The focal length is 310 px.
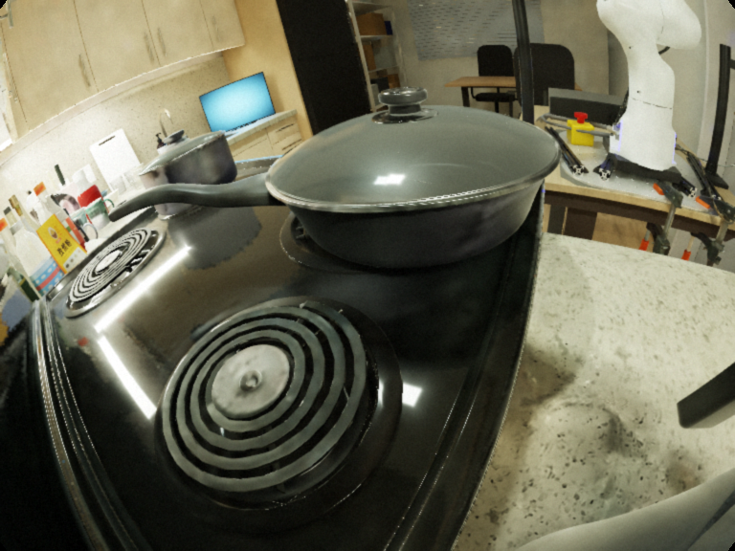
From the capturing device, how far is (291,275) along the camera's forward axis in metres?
0.277

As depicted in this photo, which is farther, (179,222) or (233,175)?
(233,175)

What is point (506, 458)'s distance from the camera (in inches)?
6.42

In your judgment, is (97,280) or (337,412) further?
(97,280)

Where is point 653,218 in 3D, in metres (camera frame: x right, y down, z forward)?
(0.628, -0.125, 0.477)

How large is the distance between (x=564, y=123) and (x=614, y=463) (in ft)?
3.700

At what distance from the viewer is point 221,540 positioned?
0.353 feet

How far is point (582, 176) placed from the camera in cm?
54.1

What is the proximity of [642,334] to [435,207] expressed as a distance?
0.224m

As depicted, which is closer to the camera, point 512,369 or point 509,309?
point 512,369

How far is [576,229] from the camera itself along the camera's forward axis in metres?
0.636

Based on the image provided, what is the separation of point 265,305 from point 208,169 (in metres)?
0.360

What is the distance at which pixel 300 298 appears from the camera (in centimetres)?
24.0

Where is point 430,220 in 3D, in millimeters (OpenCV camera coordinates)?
(36, -32, 176)

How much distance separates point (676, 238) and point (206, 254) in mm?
2046

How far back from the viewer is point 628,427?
0.481ft

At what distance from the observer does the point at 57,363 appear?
0.224 m
